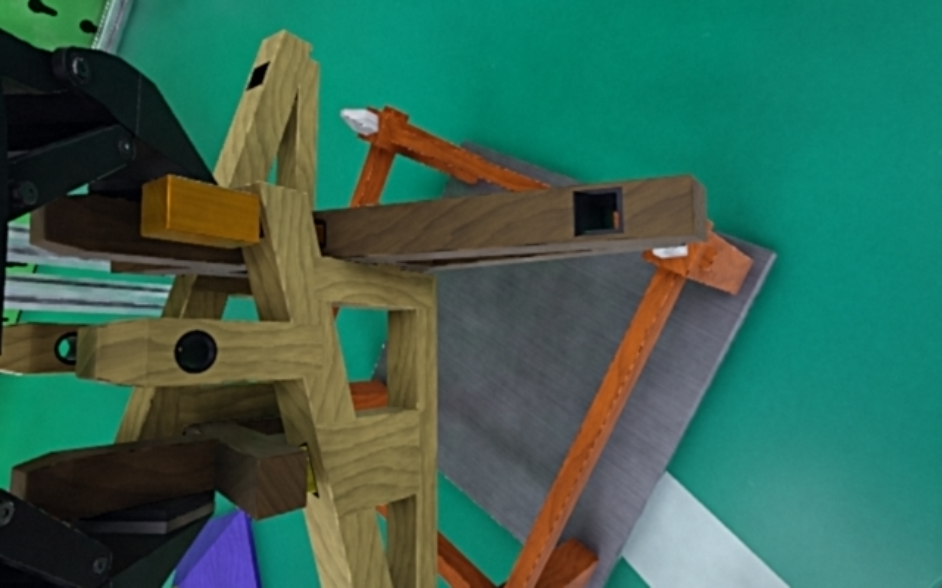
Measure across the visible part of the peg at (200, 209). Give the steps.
True span ≈ 1.5 cm
Edge pixels: (196, 243), (205, 182)
Span in pixels = √((205 - 196)² + (243 - 182)²) = 62 px
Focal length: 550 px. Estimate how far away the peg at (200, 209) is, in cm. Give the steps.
Distance from the camera = focal length · true span / span in pixels = 550 · 1.5 / 62 = 13.3 cm
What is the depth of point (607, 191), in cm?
12.9
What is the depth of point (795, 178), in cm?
23.7
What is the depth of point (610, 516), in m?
0.263
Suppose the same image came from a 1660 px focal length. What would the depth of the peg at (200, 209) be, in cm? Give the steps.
Distance from the camera = focal length · true span / span in pixels = 1660 · 1.5 / 62 = 40.2 cm
